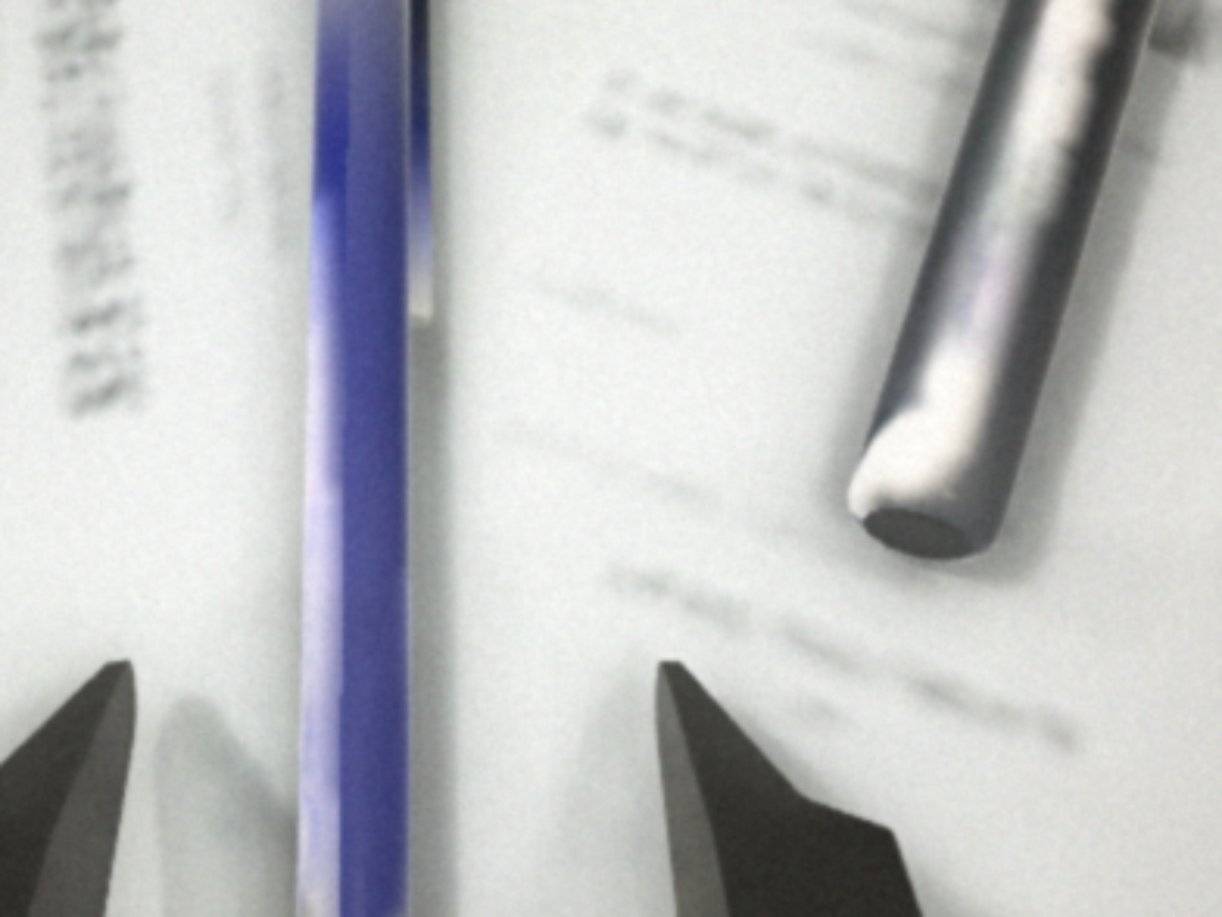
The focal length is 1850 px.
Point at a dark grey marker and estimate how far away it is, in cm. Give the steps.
Position in the image: (1020, 160)
Edge pixels: (932, 224), (1079, 268)
Size in the image = sqrt((1079 - 932)**2 + (268 - 224)**2) = 153 px
Physical size ~ 1.4 cm
Distance from the camera = focal length * physical size / size in the image = 1850 * 1.4 / 153 = 16.9 cm
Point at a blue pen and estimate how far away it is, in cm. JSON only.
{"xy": [372, 116], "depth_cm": 17.7}
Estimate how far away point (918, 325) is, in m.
0.168
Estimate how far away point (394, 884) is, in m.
0.153
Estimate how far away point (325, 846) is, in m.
0.153
